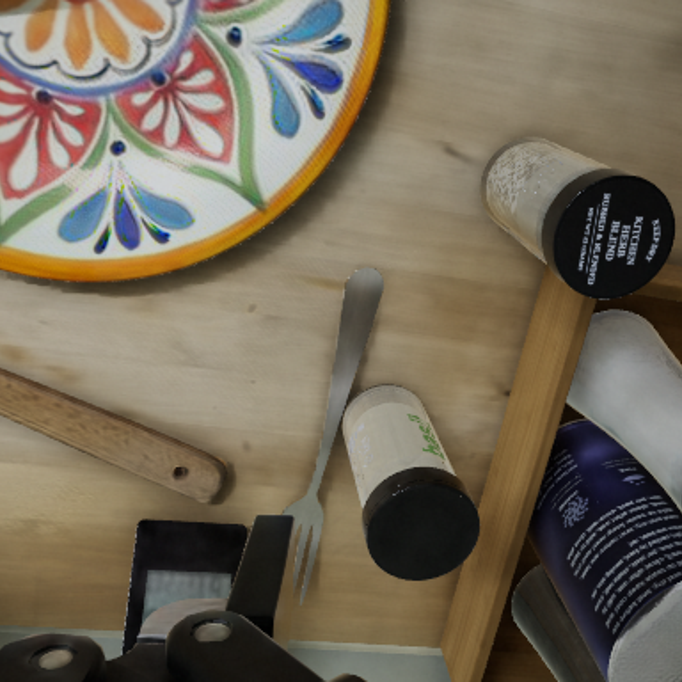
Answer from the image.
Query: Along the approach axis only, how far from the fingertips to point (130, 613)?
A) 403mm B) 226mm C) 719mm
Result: B)
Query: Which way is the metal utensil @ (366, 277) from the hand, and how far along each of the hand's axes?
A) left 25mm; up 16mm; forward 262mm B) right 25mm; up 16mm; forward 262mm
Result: A)
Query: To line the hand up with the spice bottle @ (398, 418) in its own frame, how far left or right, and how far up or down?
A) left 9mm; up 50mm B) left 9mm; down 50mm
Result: B)
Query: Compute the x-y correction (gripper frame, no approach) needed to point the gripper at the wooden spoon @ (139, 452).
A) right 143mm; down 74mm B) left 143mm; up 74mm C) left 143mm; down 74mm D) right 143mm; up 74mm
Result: C)
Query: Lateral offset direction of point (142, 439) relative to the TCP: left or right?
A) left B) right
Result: A)
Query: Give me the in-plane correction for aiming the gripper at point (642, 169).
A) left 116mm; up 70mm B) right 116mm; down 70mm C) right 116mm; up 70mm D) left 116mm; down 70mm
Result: C)
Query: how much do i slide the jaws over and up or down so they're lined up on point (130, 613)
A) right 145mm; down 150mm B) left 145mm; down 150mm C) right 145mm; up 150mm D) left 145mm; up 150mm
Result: B)
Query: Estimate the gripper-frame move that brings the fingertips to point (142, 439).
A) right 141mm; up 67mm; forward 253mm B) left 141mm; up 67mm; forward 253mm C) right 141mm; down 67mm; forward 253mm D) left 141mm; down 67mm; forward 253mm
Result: D)
